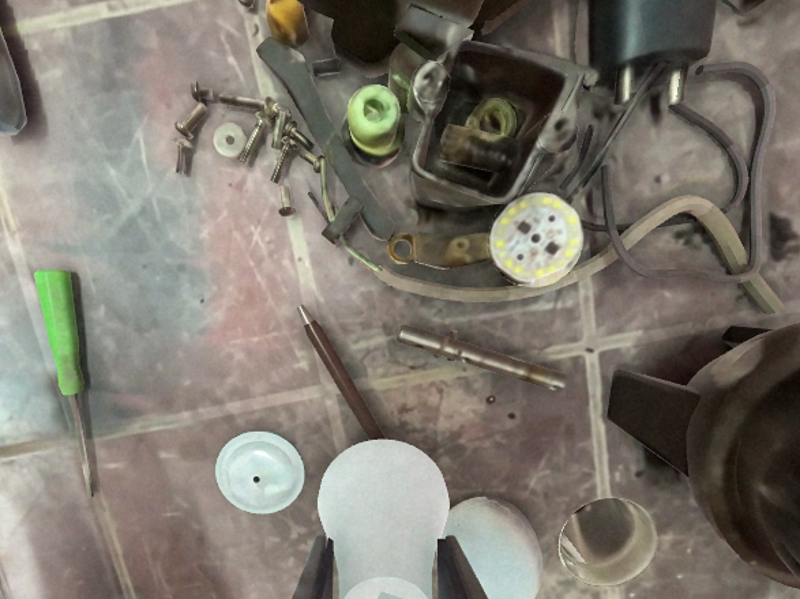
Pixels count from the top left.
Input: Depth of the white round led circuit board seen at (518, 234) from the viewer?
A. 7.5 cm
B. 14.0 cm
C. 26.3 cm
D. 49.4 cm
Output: B
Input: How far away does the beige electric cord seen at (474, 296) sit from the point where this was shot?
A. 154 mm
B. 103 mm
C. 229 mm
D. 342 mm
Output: A
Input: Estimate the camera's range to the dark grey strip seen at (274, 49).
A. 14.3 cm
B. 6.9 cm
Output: A
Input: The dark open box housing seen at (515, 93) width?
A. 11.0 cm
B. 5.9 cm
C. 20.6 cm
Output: B
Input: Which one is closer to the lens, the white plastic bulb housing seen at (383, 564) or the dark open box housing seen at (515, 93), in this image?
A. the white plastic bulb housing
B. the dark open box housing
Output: A
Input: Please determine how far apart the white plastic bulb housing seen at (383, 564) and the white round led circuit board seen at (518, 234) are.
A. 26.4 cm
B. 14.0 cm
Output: B
